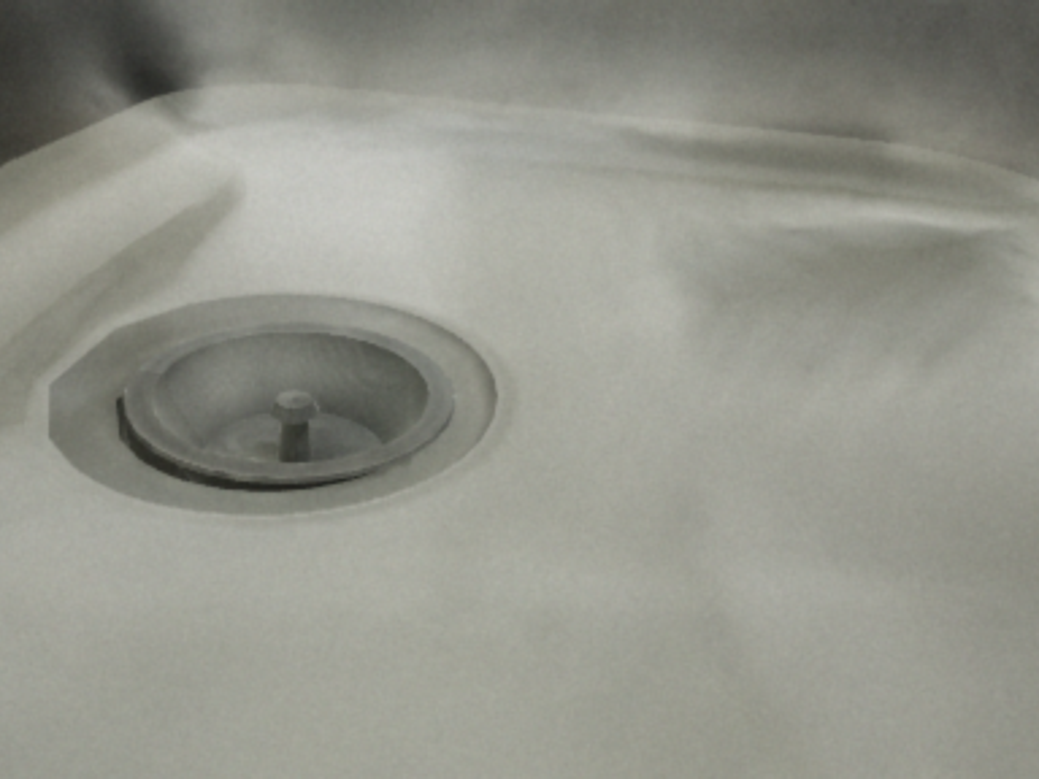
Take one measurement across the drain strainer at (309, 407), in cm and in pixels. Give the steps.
True size ≈ 7.0 cm
Edge pixels: (122, 407), (453, 407)
Size in the image = 453 - 122 = 331 px
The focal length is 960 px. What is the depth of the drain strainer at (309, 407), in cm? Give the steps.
Depth = focal length · true size / size in the image = 960 · 7.0 / 331 = 20.3 cm
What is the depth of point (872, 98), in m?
0.35
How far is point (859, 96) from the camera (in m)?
0.35
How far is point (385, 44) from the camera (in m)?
0.36
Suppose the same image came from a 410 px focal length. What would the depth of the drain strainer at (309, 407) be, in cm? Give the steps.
Depth = focal length · true size / size in the image = 410 · 7.0 / 331 = 8.7 cm
